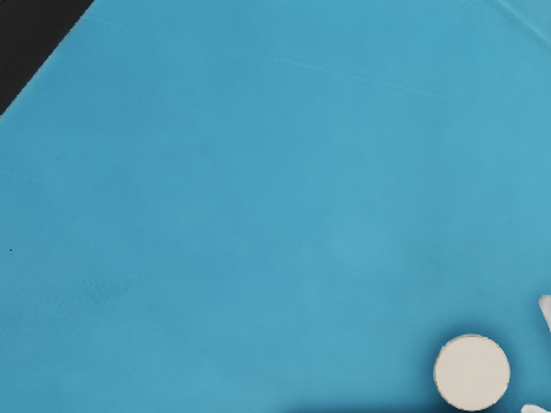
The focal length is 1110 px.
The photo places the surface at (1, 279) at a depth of 26.4 centimetres.
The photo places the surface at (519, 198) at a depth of 25.3 centimetres.
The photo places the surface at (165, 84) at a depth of 26.0 centimetres.
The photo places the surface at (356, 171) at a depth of 25.7 centimetres.
